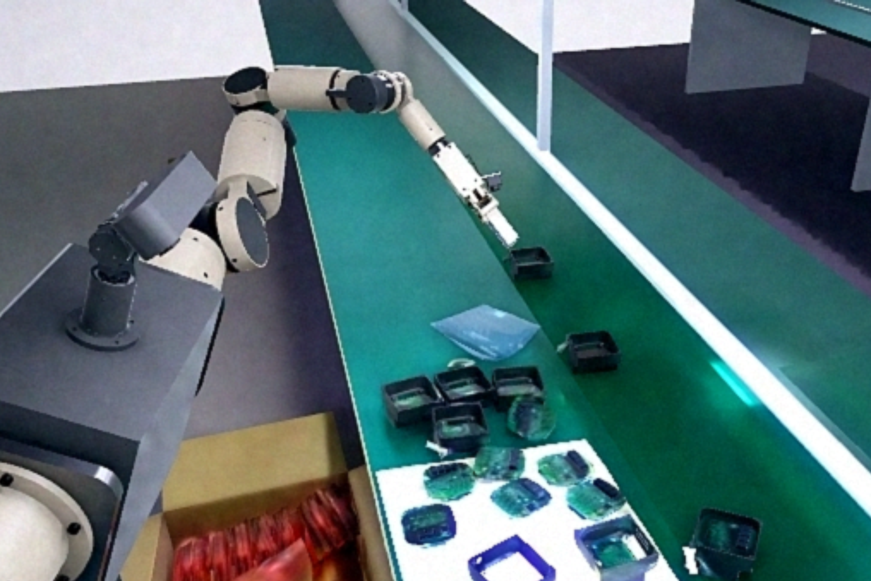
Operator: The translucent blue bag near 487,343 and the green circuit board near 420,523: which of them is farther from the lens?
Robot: the translucent blue bag
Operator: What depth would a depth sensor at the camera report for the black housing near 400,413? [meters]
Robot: 1.50 meters
